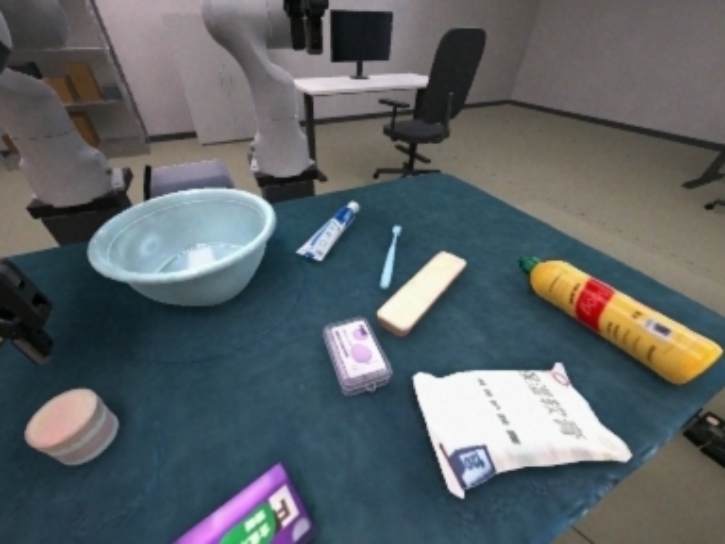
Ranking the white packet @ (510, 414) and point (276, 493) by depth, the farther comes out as the white packet @ (510, 414).
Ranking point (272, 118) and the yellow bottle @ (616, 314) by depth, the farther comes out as point (272, 118).
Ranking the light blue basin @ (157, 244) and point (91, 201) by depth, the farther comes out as point (91, 201).
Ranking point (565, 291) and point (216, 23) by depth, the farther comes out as point (216, 23).
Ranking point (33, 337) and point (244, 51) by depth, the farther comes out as point (244, 51).
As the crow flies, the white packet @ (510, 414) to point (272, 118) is 0.76 metres.
